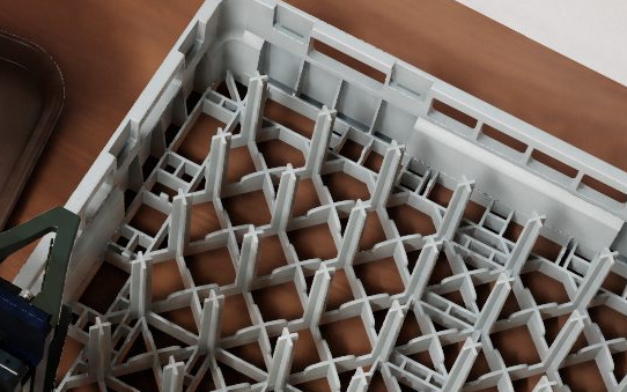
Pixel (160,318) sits 111.6 cm from the camera.
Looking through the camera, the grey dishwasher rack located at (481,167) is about 116.4 cm away.
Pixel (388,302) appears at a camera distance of 114.4 cm.
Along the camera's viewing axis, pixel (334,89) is 120.0 cm out.
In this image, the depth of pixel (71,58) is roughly 122.4 cm.
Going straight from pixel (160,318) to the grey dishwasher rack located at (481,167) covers 25.1 cm.
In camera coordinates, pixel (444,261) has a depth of 118.1 cm.
